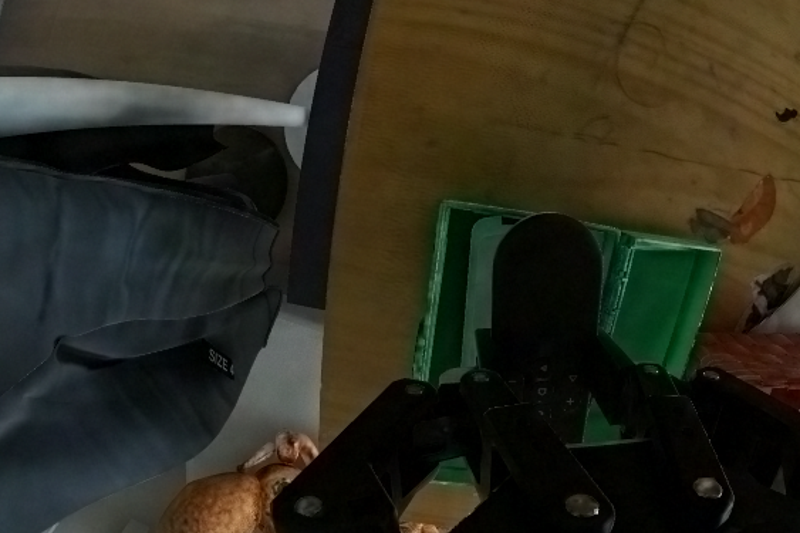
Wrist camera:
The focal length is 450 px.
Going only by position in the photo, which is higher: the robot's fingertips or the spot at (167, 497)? the robot's fingertips
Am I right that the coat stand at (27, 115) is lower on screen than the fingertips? no
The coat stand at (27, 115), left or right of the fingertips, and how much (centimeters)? left 29.5
